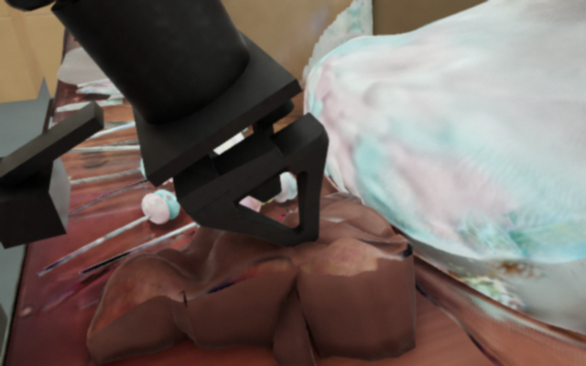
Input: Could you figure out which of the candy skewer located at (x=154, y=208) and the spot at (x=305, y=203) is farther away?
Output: candy skewer located at (x=154, y=208)
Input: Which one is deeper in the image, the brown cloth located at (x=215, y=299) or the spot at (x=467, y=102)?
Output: spot at (x=467, y=102)
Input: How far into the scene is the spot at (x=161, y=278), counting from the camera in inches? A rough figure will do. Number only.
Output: 9
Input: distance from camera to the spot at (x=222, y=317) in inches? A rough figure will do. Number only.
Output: 9
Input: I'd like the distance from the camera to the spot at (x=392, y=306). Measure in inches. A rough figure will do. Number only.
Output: 9
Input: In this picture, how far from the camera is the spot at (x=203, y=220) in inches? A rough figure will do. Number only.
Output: 7
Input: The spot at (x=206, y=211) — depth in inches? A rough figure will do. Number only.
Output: 7
